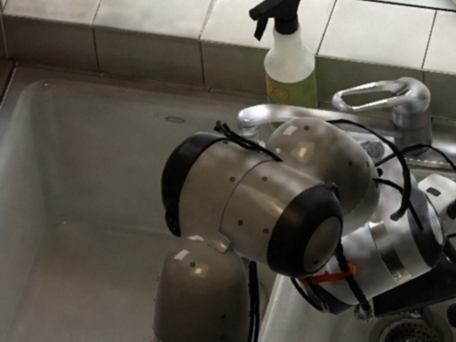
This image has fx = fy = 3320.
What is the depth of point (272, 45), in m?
4.442
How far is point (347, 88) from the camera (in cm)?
446.3
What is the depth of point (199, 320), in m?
3.680
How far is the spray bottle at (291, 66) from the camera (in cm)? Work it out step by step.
Actual size: about 6.5 cm
Edges: (264, 69), (314, 65)
Apparent size = sqrt((314 - 264)^2 + (69 - 65)^2) = 50 px
Depth = focal length * actual size / apparent size = 3320 * 6.5 / 50 = 431.6 cm
